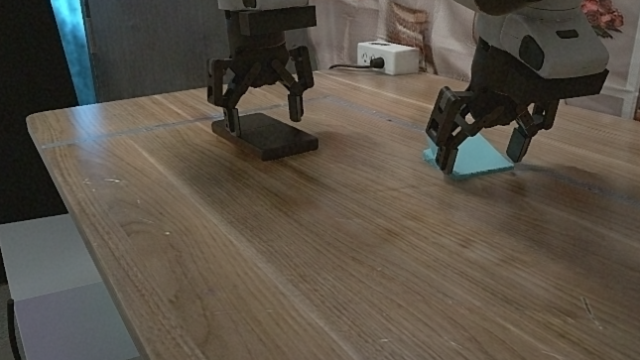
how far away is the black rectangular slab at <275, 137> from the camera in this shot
~772 mm
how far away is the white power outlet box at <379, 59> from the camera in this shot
~1195 mm
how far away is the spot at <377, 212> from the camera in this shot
~586 mm
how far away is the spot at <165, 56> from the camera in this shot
~2261 mm
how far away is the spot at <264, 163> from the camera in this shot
~732 mm
